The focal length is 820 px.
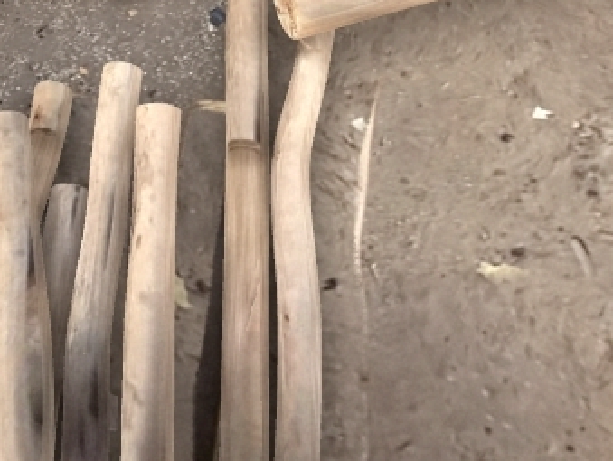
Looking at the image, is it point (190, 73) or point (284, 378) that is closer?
point (284, 378)

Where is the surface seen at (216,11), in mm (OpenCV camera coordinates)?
(-100, -243, 887)

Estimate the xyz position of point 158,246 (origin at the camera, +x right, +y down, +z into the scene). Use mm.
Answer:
(-121, 11, 683)

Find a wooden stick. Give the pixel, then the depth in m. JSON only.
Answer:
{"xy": [150, 324], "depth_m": 0.676}

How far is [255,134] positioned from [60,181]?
203 mm

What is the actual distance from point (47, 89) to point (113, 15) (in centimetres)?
12.6

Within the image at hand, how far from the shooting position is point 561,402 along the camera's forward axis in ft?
2.61

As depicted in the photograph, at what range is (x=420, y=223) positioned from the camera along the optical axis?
0.83 metres

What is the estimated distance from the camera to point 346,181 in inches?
33.02

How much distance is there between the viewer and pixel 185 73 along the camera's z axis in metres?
0.86

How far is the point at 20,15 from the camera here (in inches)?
34.47

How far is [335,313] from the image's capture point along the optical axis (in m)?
0.80

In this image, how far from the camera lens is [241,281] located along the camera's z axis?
2.464ft

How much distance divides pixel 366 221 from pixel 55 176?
0.31 meters

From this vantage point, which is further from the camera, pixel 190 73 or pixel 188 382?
pixel 190 73

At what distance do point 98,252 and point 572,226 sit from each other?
1.538 ft

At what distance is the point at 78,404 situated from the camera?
2.280 feet
